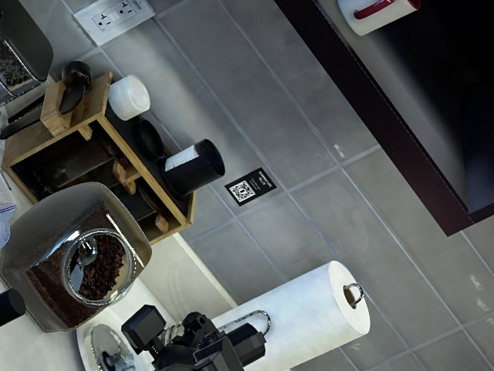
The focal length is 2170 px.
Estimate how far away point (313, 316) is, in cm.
357.7
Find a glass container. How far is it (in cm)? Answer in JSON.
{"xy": [49, 244], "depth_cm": 324.4}
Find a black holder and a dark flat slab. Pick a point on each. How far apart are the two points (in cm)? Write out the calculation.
Black holder: pixel (208, 168), depth ≈ 348.0 cm
Dark flat slab: pixel (76, 97), depth ≈ 341.0 cm
Offset across the image ≈ 23.6 cm
Depth offset = 348.0 - 341.0 = 7.0 cm
Distance = √(offset across the image² + depth offset²) = √(23.6² + 7.0²) = 24.6 cm
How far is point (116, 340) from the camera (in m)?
3.504
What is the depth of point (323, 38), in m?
3.059
